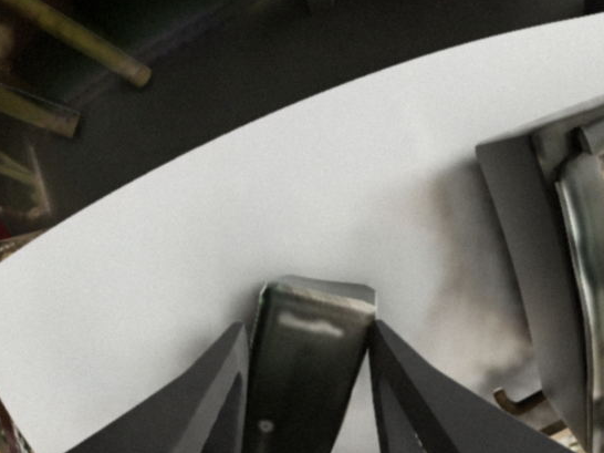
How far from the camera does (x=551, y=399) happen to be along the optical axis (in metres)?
0.09

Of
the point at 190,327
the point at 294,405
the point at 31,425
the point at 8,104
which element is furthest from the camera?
the point at 8,104

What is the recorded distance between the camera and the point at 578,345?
6.5cm

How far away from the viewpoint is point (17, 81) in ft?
1.63

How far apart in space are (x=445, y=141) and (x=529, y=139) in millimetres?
54

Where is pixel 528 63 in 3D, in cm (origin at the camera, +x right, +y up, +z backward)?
(8.2, 5.9, -10.5)

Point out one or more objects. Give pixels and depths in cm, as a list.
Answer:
- dark rectangular box (292, 418): 10.8 cm

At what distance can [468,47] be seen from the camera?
0.351 ft

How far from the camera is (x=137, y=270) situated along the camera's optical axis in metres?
0.13

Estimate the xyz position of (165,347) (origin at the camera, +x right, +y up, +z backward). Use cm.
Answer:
(-5.7, -5.0, -13.8)

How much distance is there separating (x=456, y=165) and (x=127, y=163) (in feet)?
1.71

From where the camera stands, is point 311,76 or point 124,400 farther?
point 311,76

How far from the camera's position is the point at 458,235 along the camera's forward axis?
4.64 inches

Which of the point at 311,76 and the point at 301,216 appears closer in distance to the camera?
the point at 301,216

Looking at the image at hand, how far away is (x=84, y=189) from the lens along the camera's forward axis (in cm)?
52.0

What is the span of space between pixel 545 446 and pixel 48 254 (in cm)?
18.4

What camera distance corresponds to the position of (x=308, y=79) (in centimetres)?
50.4

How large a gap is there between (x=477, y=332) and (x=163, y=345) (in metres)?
0.12
